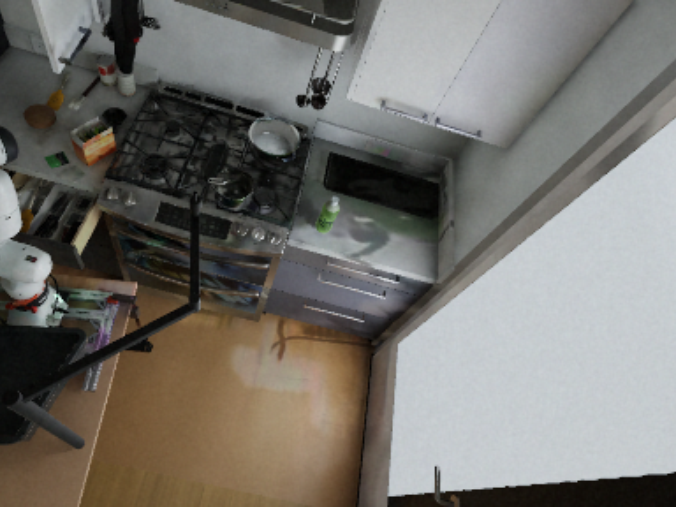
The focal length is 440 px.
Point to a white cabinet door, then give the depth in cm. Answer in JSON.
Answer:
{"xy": [502, 85], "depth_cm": 147.6}

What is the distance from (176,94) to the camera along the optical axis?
1976 millimetres

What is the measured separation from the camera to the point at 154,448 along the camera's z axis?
2081 mm

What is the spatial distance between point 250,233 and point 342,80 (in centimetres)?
77.0

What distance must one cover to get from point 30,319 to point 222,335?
113.2 centimetres

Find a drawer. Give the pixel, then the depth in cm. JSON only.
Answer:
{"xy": [330, 293], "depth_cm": 220.8}

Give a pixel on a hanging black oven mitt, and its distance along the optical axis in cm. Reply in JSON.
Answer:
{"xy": [129, 13], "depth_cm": 131.2}

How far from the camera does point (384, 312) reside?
90.63 inches

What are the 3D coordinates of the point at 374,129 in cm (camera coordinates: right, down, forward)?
(16.8, -58.7, 210.1)

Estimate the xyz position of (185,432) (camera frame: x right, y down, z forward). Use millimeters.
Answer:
(-761, 892, 2156)

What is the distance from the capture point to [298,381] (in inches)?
96.32

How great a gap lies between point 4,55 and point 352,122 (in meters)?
1.602

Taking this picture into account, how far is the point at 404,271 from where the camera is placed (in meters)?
1.908

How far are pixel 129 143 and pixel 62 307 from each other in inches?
28.10

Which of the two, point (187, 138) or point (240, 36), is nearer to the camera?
point (240, 36)

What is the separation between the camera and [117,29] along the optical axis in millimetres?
1428

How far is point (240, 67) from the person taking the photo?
190.6 cm

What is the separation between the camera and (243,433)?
87.82 inches

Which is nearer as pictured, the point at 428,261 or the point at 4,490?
the point at 4,490

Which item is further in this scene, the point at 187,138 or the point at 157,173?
the point at 187,138

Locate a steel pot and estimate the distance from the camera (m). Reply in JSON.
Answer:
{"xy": [271, 141], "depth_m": 1.996}
